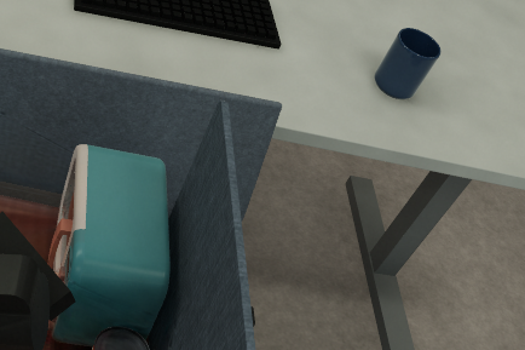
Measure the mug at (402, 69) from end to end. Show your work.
Actual size ≈ 12.1 cm
Endpoints: (387, 94), (425, 33)
Size in pixels = √((425 − 387)² + (94 − 33)²) = 72 px
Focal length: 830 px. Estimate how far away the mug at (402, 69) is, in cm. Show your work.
Distance from the camera = focal length × actual size / size in pixels = 830 × 12.1 / 72 = 139.5 cm
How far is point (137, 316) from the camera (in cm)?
94.2
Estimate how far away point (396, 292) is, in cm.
217.0
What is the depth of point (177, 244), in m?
0.99
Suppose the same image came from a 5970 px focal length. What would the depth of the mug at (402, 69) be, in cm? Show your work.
Distance from the camera = focal length × actual size / size in pixels = 5970 × 12.1 / 72 = 1003.3 cm
